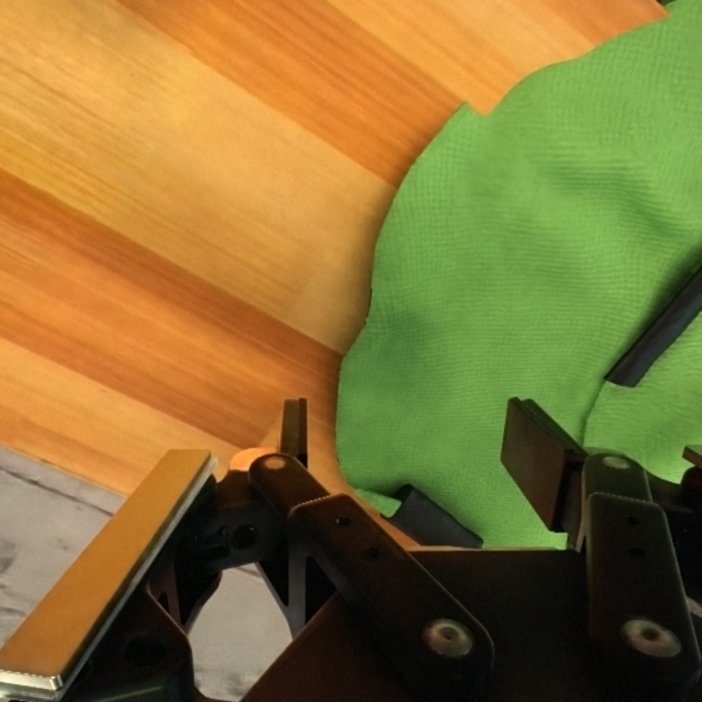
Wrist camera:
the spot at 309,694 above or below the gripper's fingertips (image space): Below.
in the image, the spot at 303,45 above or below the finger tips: Above.
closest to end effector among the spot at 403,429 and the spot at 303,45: The spot at 403,429.
